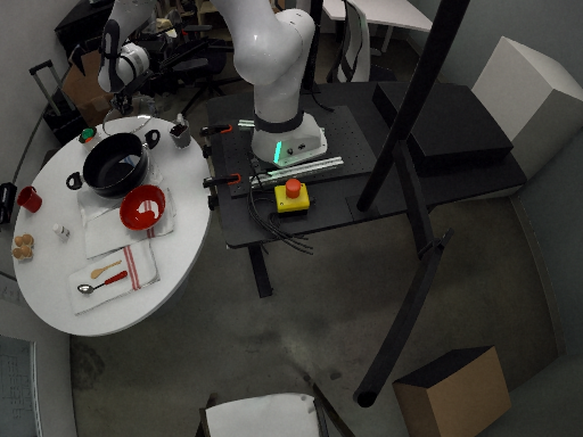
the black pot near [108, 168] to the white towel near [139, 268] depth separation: 155 millimeters
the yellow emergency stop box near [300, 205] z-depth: 701 millimeters
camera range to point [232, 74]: 2258 millimeters
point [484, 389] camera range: 897 millimeters
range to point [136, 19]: 502 millimeters
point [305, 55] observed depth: 556 millimeters
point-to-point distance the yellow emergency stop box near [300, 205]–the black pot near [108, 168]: 763 millimeters
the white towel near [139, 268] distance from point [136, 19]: 692 millimeters
